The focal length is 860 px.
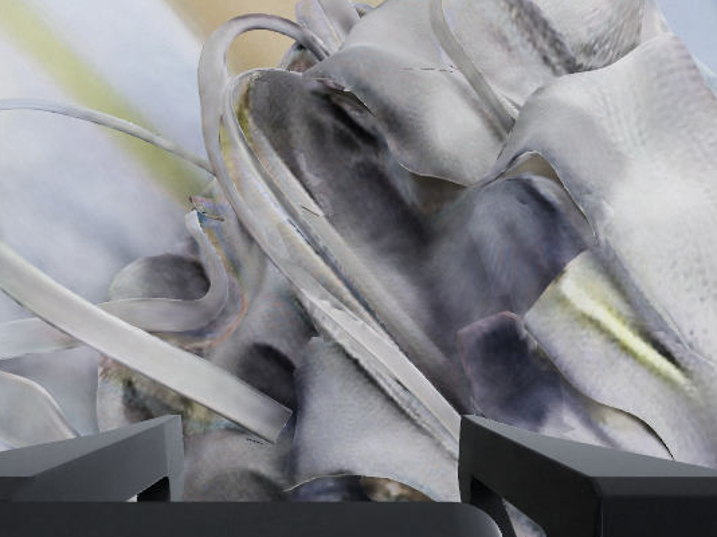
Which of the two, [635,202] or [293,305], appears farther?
[293,305]

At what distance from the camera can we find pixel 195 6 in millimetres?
597

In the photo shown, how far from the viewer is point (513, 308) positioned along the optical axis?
0.308 metres

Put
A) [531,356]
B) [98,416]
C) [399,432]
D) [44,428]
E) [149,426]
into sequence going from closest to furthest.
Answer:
[149,426]
[44,428]
[399,432]
[531,356]
[98,416]

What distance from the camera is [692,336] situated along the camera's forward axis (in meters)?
0.289

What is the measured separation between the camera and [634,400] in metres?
0.285

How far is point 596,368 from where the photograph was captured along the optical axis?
29.0 cm

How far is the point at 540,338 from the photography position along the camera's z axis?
29.4cm

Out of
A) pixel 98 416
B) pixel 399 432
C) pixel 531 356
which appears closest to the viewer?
pixel 399 432

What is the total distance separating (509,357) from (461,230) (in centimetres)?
5.2

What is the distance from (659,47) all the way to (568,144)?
0.067 m

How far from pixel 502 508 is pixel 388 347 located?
5.75 inches

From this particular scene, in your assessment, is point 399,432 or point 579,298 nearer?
point 579,298

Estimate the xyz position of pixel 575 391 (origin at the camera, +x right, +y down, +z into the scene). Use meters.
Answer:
(0.081, 0.046, 0.322)

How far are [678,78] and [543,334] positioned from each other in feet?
0.352

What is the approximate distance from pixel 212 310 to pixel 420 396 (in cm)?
11.0

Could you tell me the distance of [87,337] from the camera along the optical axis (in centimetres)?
28.7

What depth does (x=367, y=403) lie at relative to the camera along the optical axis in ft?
0.996

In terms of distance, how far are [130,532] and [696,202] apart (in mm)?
238

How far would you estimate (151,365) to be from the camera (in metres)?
0.296

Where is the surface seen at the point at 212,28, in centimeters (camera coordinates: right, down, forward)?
(-10.3, -16.9, 60.5)

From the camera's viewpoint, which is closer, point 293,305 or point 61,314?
point 61,314

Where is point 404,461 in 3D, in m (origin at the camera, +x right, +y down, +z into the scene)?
(0.016, 0.066, 0.292)
